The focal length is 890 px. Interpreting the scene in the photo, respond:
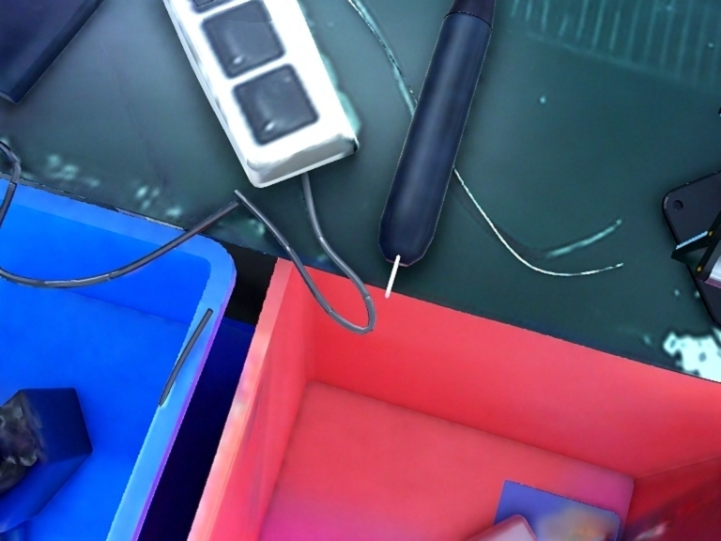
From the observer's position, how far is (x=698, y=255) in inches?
19.64

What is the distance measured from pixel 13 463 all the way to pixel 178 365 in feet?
0.79

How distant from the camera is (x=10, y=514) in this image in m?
0.81

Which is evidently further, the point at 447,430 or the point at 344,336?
the point at 447,430

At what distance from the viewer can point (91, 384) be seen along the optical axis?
920mm

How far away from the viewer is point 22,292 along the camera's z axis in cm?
93.3

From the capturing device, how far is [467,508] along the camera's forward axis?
95.3 centimetres

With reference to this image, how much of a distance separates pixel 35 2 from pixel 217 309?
240mm

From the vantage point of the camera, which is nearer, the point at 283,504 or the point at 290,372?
the point at 290,372

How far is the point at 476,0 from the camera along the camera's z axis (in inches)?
23.11

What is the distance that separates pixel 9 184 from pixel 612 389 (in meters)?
0.51

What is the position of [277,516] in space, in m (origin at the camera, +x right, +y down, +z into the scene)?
(-0.088, 0.260, 0.939)

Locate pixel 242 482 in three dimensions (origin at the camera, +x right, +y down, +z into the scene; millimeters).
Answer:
(-95, 170, 712)

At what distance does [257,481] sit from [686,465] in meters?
0.42

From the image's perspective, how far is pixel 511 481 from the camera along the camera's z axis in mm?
961

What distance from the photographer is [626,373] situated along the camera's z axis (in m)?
0.73

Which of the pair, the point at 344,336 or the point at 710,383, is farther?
the point at 344,336
